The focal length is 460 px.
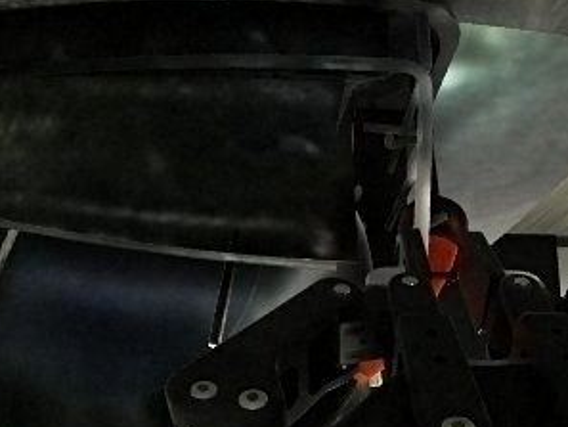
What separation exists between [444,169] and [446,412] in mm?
385

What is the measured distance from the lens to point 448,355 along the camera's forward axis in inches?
3.24

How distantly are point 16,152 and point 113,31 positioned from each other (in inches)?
3.32

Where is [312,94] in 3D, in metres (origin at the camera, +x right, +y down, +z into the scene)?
(0.013, -0.055, 0.208)

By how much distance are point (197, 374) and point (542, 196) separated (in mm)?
487

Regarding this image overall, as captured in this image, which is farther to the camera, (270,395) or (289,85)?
(289,85)

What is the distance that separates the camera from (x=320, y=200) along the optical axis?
19.7 cm

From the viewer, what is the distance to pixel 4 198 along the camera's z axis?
210mm

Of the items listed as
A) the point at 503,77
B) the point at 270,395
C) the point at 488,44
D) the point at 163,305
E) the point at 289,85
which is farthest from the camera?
the point at 503,77

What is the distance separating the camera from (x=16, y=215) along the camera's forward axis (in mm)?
208

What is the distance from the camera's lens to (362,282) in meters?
0.202

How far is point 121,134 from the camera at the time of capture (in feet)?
0.694

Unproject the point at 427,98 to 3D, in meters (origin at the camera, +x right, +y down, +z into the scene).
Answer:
(0.062, -0.050, 0.190)

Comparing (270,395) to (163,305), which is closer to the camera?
(270,395)

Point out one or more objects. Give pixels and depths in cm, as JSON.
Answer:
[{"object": "black dish rack", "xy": [205, 134], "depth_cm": 20.8}]

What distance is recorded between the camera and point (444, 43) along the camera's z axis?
22.7 centimetres

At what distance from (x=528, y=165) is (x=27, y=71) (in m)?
0.414

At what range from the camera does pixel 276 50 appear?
0.220 meters
